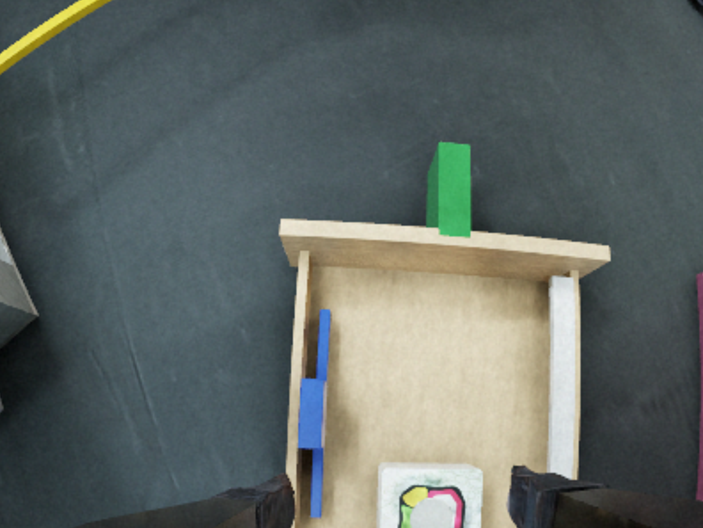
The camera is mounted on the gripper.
Which is the more faraway one, the spot at [197, 328] or the spot at [396, 63]?
The spot at [396, 63]
What's the depth to the spot at [394, 285]? A rough figure will do.
22 cm
How far is the spot at [671, 521] from me, looking through this camera? A rough figure will do.
6 cm
From where the camera stands, is the spot at [15, 262] or the spot at [368, 525] closer?
The spot at [368, 525]
Depth reading at the spot at [66, 521]? A rough figure will do.
19 cm
